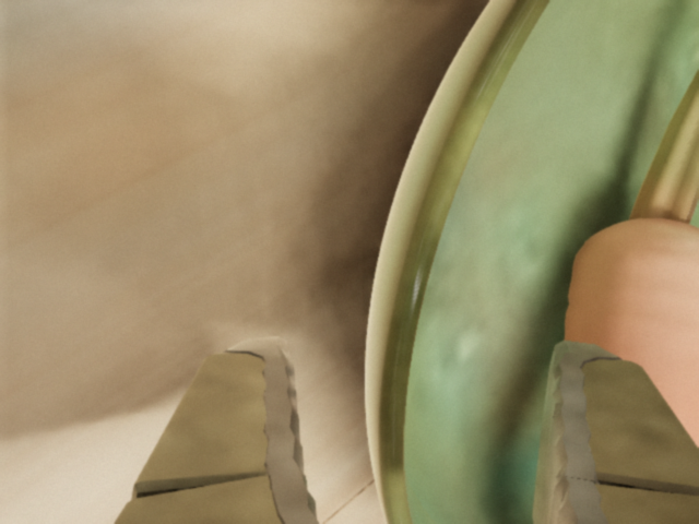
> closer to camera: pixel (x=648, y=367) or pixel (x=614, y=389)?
Pixel (x=614, y=389).
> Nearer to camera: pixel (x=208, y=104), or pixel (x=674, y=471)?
Pixel (x=674, y=471).
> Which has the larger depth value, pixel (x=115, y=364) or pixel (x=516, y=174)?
Pixel (x=516, y=174).
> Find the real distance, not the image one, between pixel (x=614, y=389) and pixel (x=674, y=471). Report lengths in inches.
0.8 inches.
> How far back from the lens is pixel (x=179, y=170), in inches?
5.3 inches.
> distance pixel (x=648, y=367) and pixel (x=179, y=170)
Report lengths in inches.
4.6 inches.
